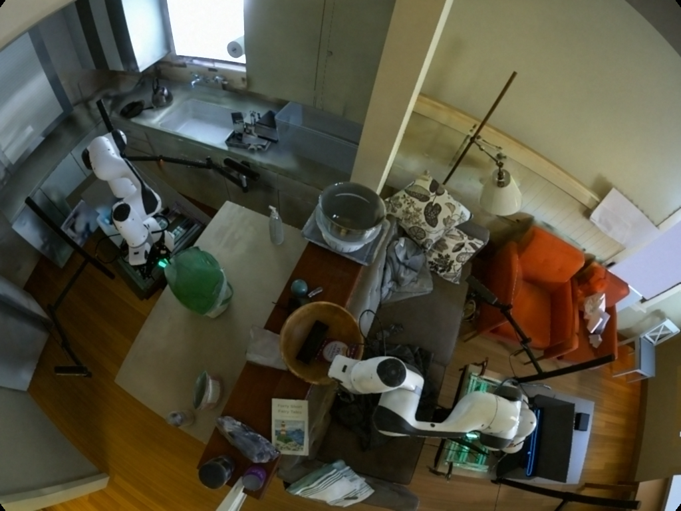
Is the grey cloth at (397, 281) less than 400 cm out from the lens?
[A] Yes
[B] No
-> [A] Yes
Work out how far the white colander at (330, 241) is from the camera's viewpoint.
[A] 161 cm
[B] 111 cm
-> [B] 111 cm
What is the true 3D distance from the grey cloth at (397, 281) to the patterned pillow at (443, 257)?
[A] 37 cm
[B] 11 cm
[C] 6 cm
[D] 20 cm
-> [A] 37 cm
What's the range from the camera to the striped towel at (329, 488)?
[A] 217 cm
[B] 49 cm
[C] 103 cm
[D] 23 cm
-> [C] 103 cm
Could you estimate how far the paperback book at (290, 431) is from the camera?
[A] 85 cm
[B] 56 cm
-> [A] 85 cm
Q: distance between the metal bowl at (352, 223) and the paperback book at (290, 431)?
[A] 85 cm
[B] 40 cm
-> [A] 85 cm
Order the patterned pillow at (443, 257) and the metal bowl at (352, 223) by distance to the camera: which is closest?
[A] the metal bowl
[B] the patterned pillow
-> [A] the metal bowl
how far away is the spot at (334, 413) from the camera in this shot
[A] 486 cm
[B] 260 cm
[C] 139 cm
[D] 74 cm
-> [C] 139 cm
